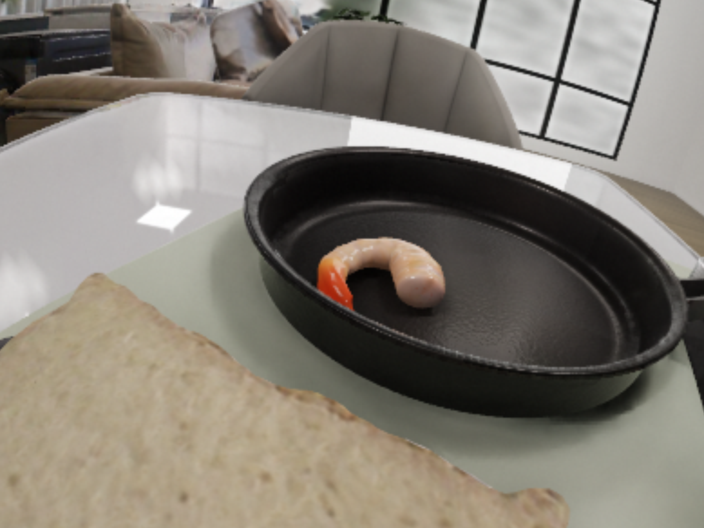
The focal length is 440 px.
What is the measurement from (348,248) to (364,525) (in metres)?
0.111

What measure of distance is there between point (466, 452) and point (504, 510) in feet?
0.105

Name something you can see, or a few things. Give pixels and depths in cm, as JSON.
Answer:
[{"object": "shrimp", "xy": [344, 259], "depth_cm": 15.0}, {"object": "black round frying pan", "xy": [590, 304], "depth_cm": 16.4}]

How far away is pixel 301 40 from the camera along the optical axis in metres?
0.700

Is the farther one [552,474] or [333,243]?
[333,243]

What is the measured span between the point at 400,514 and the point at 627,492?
2.44 inches

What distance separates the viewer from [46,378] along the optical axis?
6.3cm

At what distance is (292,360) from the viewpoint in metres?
0.107

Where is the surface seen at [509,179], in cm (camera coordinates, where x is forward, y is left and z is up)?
(21.5, -8.1, 4.4)

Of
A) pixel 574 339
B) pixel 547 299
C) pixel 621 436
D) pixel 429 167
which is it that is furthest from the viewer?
pixel 429 167

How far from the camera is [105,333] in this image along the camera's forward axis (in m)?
0.075

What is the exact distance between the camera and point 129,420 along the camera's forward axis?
60 mm

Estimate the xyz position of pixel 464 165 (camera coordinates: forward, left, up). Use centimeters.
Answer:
(22.1, -5.8, 5.1)

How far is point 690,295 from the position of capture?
0.439 ft

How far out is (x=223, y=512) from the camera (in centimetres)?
5.1

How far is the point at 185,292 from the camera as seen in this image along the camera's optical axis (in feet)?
0.407

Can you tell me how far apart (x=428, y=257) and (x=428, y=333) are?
0.094 ft

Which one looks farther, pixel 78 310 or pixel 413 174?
pixel 413 174
